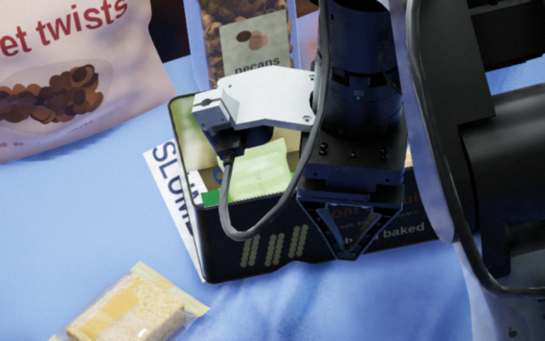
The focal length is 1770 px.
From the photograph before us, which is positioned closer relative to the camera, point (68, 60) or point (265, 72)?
point (265, 72)

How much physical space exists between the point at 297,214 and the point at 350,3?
27.1 centimetres

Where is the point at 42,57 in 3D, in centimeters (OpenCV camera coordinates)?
(-17.6, -8.7, 135.4)

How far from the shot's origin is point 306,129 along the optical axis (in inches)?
43.82

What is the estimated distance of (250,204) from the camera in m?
1.265

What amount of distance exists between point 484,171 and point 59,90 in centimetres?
64.2

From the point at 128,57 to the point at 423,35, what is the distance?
2.089ft

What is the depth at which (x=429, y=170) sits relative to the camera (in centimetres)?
82.0

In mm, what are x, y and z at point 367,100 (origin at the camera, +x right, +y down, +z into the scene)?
(59, -43, 1089)

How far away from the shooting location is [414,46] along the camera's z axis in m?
0.748

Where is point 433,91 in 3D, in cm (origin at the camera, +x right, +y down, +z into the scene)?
(7.2, -3.5, 79.2)

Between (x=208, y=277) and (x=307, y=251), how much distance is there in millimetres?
76

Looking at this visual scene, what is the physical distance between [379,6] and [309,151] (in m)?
0.105

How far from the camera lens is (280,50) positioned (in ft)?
4.605

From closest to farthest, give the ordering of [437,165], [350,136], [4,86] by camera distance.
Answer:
[437,165] < [350,136] < [4,86]

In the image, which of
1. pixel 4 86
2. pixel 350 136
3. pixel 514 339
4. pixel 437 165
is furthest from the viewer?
pixel 4 86

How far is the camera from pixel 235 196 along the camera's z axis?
4.358 feet

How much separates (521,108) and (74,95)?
640 mm

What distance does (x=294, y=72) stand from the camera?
1147mm

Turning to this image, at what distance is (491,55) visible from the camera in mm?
829

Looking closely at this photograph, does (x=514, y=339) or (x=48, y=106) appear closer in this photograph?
(x=514, y=339)

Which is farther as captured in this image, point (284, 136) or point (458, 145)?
point (284, 136)

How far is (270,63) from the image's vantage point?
4.624ft
